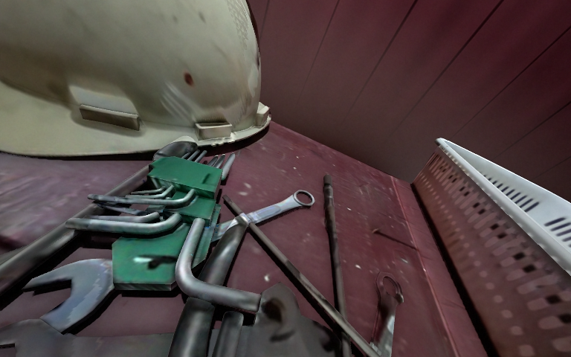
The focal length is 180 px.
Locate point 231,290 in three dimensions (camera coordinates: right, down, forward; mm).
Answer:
(-25, 52, 83)

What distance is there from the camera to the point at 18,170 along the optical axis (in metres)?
0.11

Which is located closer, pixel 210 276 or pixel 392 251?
pixel 210 276

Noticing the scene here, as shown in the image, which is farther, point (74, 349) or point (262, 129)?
point (262, 129)

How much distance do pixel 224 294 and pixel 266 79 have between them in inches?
27.57

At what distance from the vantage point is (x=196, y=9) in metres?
0.14

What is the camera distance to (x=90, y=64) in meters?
0.12

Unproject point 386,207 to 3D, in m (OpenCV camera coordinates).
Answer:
(0.138, 0.040, 0.242)

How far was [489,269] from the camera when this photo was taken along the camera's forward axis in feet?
0.51

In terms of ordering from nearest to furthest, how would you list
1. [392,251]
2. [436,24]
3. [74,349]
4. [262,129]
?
1. [74,349]
2. [392,251]
3. [262,129]
4. [436,24]

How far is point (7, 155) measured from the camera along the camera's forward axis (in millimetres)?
118

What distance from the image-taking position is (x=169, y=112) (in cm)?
15.2

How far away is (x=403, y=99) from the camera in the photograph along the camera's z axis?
1.982 feet

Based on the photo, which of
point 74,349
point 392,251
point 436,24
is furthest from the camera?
point 436,24

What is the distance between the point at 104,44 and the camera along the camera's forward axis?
117 mm

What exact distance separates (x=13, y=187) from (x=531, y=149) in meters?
1.16

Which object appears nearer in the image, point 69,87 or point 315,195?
point 69,87

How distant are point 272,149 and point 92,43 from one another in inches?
6.91

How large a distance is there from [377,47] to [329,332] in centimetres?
70.3

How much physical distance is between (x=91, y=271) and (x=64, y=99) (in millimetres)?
126

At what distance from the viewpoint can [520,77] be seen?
0.52m

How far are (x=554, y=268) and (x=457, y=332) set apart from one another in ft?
0.26

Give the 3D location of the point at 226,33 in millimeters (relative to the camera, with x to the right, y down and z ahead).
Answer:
(-52, -128, 156)
